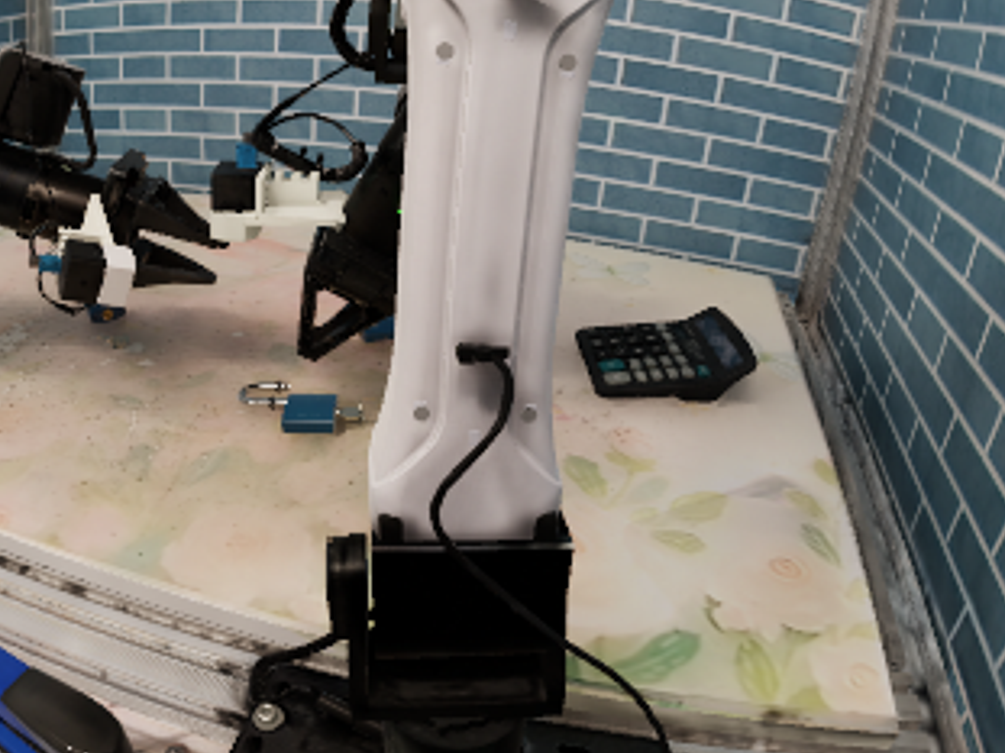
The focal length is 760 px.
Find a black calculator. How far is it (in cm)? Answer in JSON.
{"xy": [625, 357], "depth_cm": 67.2}
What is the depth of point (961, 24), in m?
0.563
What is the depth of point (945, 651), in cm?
48.6
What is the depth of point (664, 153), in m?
0.925
